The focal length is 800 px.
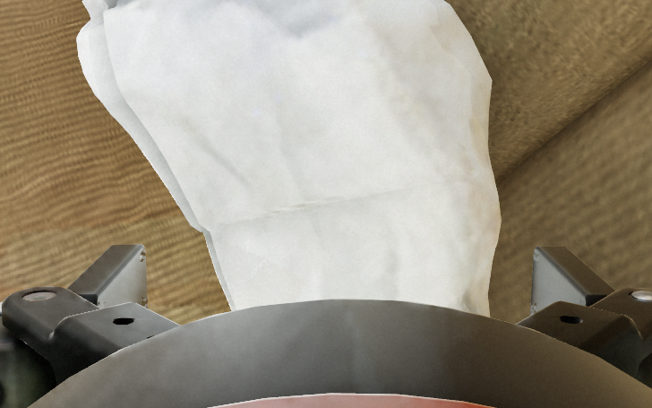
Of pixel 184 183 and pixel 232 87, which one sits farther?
pixel 184 183

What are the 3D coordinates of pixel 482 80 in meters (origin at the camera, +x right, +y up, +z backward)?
(0.034, 0.027, -0.175)

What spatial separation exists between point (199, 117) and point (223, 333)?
0.117 m

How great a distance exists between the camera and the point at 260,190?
0.554 ft

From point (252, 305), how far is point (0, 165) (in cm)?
17.8

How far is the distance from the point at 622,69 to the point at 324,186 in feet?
0.253

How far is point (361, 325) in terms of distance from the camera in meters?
0.050

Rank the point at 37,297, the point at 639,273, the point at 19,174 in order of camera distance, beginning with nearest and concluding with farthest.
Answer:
the point at 37,297 < the point at 639,273 < the point at 19,174

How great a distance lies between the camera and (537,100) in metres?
0.199

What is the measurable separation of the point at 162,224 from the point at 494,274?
0.167 m

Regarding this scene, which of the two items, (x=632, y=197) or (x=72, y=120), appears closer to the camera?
(x=632, y=197)

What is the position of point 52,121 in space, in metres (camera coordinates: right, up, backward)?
(-0.115, 0.035, -0.334)

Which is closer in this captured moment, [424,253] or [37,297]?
[37,297]

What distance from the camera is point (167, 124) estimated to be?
17.3 centimetres

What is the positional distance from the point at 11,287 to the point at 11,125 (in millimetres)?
67

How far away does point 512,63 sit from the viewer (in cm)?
19.7

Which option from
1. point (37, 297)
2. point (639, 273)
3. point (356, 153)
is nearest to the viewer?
point (37, 297)

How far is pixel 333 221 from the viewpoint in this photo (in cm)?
16.9

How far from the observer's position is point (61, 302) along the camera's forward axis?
12.8 centimetres

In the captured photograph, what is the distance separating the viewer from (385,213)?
163 millimetres

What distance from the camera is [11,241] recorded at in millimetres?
313

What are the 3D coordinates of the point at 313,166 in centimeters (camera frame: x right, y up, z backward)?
(-0.2, 0.8, -16.2)

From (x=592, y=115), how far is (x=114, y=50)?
11.5cm
